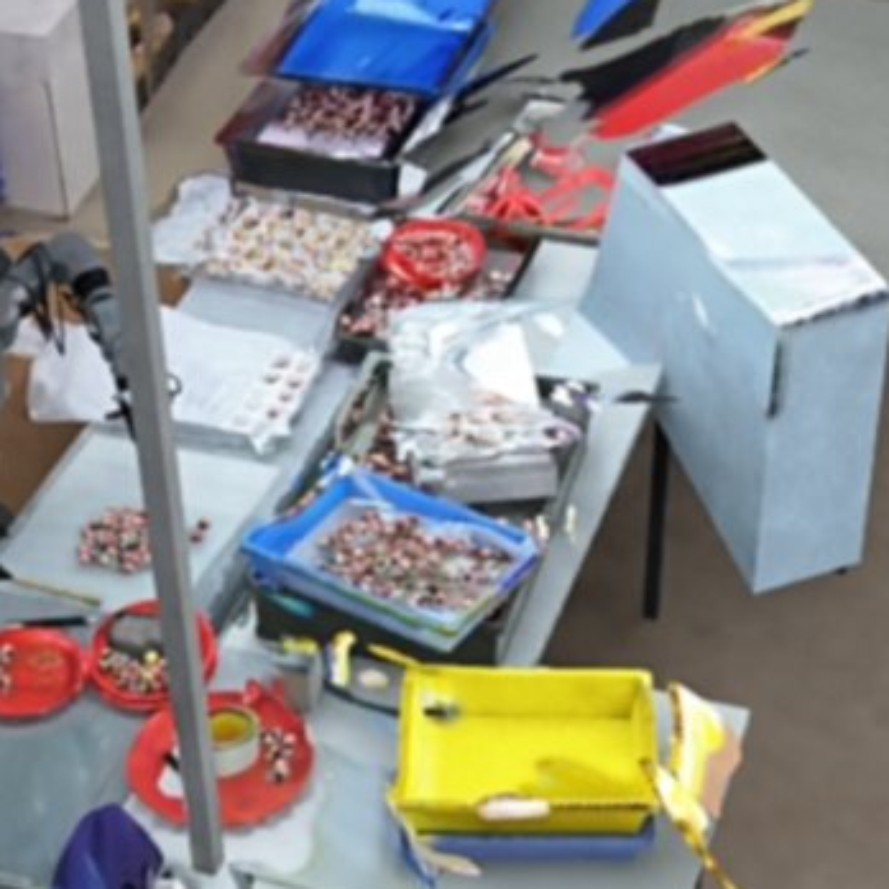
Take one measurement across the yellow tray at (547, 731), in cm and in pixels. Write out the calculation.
Actual span ≈ 33.2 cm
Edges: (398, 746), (656, 751)
Span in the image = √((656 - 398)² + (751 - 746)²) = 258 px
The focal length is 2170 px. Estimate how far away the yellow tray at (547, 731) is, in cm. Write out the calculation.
Depth = focal length · actual span / span in the image = 2170 · 33.2 / 258 = 279.2 cm
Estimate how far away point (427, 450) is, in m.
3.20
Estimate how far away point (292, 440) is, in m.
3.57
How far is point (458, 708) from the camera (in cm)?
297.7
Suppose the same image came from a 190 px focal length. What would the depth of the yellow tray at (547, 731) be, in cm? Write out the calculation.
Depth = focal length · actual span / span in the image = 190 · 33.2 / 258 = 24.4 cm
